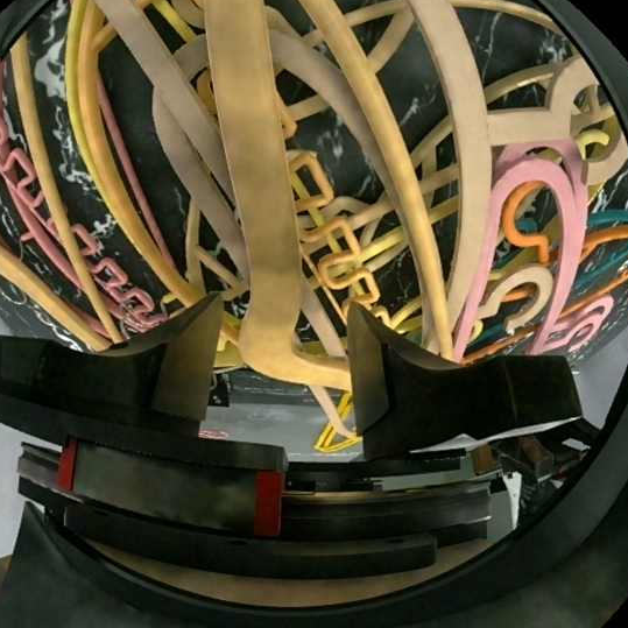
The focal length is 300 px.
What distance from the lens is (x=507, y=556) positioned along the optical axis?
10mm

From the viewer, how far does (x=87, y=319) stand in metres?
0.25

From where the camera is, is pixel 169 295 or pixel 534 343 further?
pixel 534 343

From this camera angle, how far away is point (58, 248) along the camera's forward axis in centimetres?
19.3

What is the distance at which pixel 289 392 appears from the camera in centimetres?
44.9

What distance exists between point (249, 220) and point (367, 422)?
0.318 ft

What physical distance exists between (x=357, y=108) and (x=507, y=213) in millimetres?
116

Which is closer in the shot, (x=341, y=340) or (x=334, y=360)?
(x=334, y=360)

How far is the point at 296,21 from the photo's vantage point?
100 mm

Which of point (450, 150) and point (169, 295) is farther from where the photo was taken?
point (169, 295)

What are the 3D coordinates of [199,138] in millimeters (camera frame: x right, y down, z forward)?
(-45, -74, 101)

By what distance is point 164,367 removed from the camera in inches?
3.11

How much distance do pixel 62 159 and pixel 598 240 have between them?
409mm

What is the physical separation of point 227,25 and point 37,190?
20.6 cm

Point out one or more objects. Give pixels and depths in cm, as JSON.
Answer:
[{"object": "tan hanger", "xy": [392, 32], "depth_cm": 9.2}, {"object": "pink plastic hanger", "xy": [516, 176], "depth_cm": 11.6}, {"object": "light orange hanger", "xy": [146, 242], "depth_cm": 14.8}, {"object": "wooden hanger", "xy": [269, 170], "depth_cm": 10.5}, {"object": "beige plastic hanger", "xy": [473, 176], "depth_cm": 11.2}]

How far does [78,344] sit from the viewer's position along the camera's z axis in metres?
0.32

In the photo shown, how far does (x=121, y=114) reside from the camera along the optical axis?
125mm

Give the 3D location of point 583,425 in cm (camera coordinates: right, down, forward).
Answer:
(28.4, 10.9, 20.3)
